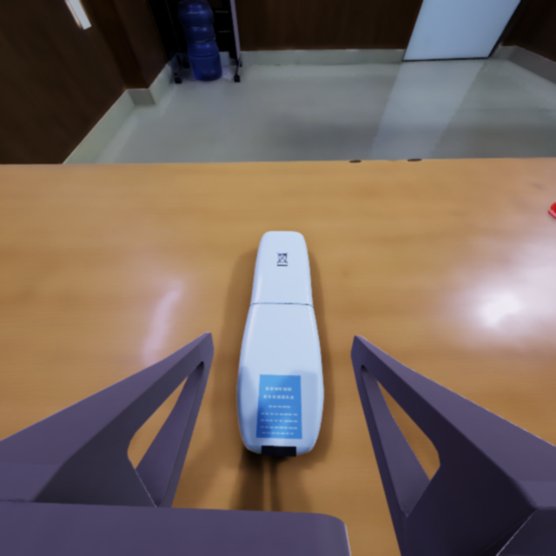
Estimate the camera's range to the white remote control near [280, 408]. Round it. Reply in plain English.
The camera is 5 inches from the white remote control near [280, 408].
Please report the distance between the lens and the white battery cover near [285, 279]. Round it. Reply in plain English.
About 6 inches from the camera.
Taking point [194, 347] as the closer one, how much farther is point [66, 268]? Round it. Reply in plain English.
About 4 inches.
In terms of distance to the camera, which is greater: point [243, 354] or point [154, 281]? Reply in plain English.
Point [154, 281], I'd say.
Give me the depth of point [415, 202]. Round it. Reply in plain English.
Somewhere near 9 inches.
